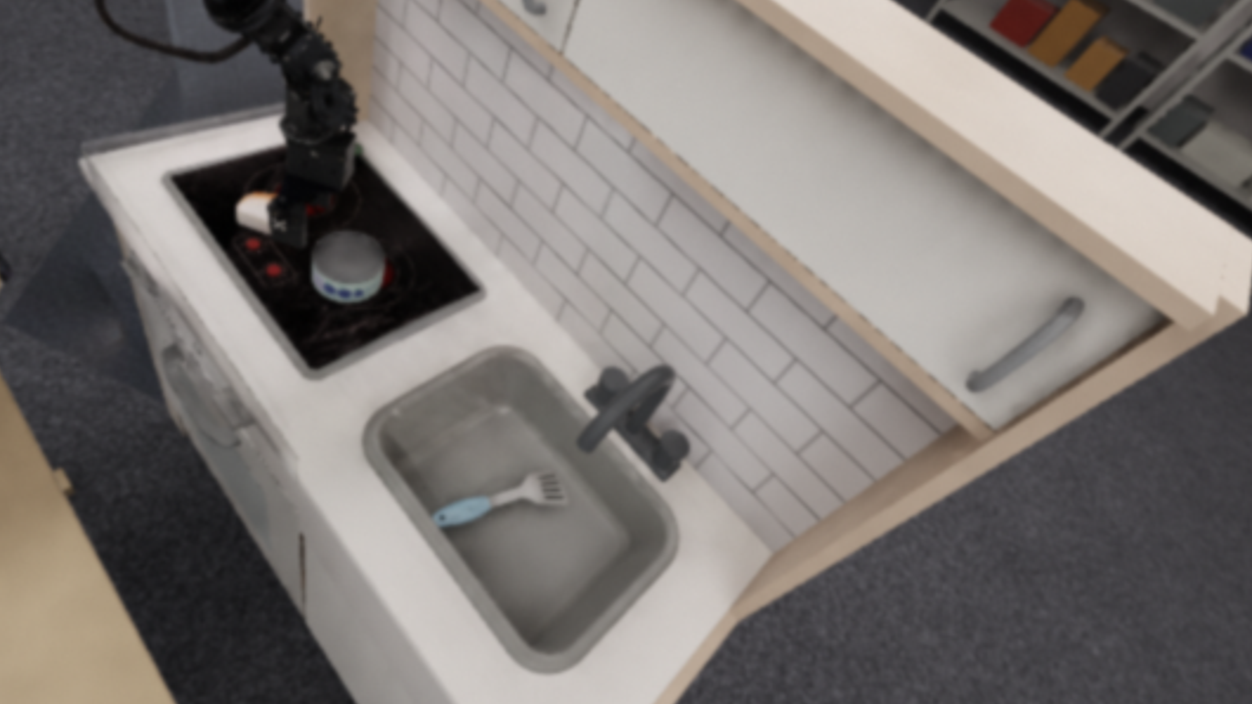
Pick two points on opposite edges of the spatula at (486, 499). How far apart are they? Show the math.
Physical span: about 11.2 cm
Opposite edges: (441, 508), (562, 486)
Span in the image = sqrt((562 - 441)^2 + (508 - 486)^2) = 123 px
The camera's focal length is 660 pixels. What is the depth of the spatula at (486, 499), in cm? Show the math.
Distance = focal length * physical span / span in the image = 660 * 11.2 / 123 = 60.1 cm
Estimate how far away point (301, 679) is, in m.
0.86
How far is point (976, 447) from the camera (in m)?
0.34
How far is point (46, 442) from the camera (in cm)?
94.1
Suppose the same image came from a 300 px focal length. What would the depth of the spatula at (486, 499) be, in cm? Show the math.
Distance = focal length * physical span / span in the image = 300 * 11.2 / 123 = 27.3 cm
